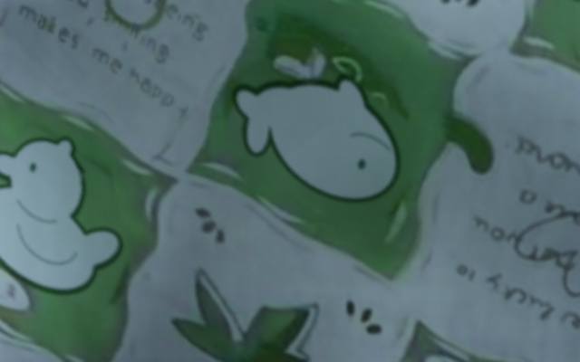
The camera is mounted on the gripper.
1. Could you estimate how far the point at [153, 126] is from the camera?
10.7 cm
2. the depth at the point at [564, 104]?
10.1 cm
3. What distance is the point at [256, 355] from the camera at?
10.6 cm
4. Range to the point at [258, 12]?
10.5 cm
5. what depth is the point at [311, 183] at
10.5 cm
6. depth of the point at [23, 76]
10.9 cm
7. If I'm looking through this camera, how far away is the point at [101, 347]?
10.9 cm
